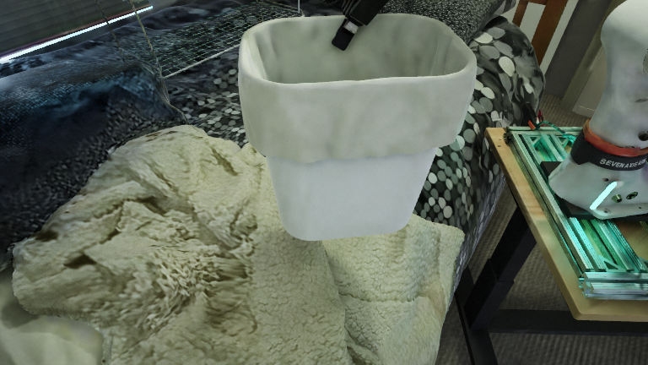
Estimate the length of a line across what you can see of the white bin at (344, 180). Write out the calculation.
Actual size: about 25.1 cm
Opposite edges: (244, 131), (463, 122)
Size in pixels = sqrt((463 - 244)^2 + (131 - 122)^2) = 219 px
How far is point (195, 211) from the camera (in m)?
0.707
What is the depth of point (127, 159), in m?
0.787
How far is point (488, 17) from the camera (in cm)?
148.4
